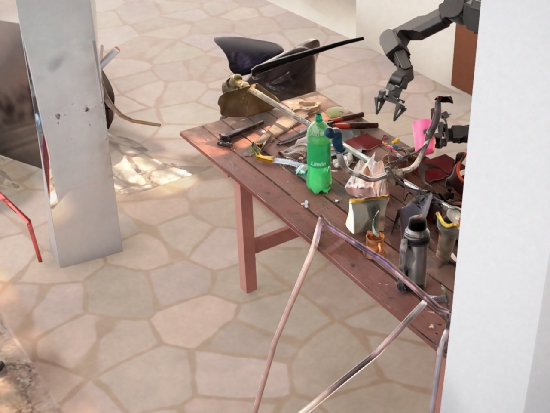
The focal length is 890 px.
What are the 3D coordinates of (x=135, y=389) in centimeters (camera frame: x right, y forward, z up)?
(-59.5, 377.9, -77.9)

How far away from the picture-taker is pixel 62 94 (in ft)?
13.776

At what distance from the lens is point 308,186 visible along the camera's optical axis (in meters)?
3.619

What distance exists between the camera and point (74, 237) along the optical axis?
4.564m

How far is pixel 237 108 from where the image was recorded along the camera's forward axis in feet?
13.752

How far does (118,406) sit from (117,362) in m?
0.284

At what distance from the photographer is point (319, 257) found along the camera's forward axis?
4.591 meters

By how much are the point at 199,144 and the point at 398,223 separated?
42.13 inches

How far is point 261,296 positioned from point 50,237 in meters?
1.194

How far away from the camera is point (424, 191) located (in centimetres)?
338.1

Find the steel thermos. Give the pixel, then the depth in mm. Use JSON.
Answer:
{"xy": [408, 264], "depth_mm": 2996}

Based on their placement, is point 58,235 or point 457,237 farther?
point 58,235

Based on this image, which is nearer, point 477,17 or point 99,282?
point 477,17

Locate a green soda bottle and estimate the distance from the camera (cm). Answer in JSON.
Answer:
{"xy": [315, 136], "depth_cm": 347.2}

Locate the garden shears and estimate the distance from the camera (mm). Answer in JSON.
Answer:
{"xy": [340, 119], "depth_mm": 4098}

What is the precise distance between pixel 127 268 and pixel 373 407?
1594 millimetres

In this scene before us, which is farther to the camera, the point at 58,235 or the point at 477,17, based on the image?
the point at 58,235

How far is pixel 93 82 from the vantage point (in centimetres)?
424.1

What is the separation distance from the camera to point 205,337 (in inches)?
159.77

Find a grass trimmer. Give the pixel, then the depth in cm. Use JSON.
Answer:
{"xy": [256, 100], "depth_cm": 422.9}

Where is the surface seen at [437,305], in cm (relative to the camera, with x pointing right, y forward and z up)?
(51.1, 279.5, -31.0)
